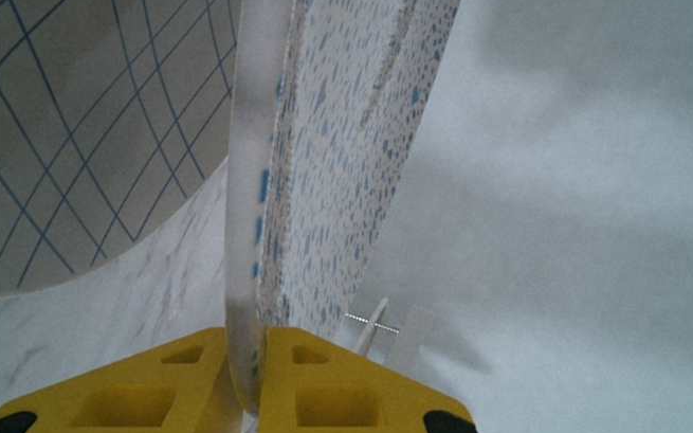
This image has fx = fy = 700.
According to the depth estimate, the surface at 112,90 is 18 cm from the camera.
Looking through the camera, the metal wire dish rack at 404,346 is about 43 cm away.
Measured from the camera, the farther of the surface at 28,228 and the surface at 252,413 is the surface at 28,228.
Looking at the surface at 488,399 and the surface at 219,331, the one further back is the surface at 488,399.
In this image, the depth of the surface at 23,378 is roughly 23 cm.
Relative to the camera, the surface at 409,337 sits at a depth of 44 cm.
